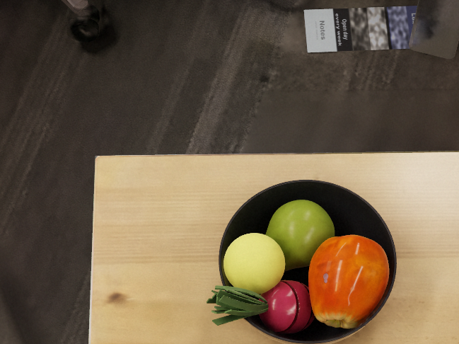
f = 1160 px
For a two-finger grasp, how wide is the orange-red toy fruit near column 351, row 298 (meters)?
Roughly 0.076 m.
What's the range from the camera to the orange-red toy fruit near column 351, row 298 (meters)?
About 1.082 m from the camera.
